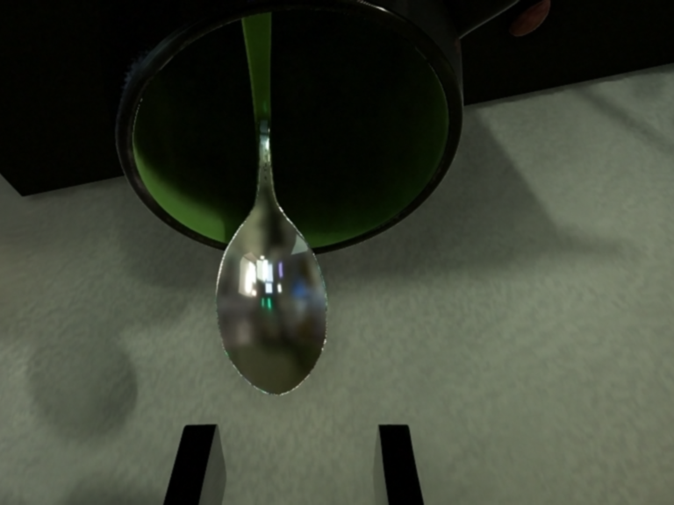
Quick one: depth of the almond @ (x=523, y=23)? Give it in metres. Format: JSON
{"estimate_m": 0.227}
Quick one: depth of the spot at pixel (x=60, y=19)? Give it in metres. Format: JSON
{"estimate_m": 0.200}
Quick one: depth of the silver spoon @ (x=276, y=317)? Give it in metres. Format: JSON
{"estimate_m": 0.156}
Quick one: depth of the spot at pixel (x=368, y=164)? Give it in metres. Format: JSON
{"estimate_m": 0.186}
Quick one: depth of the spot at pixel (x=332, y=104)? Give it in metres. Format: JSON
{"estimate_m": 0.211}
Quick one: depth of the spot at pixel (x=254, y=98)? Give it in metres. Format: JSON
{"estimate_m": 0.155}
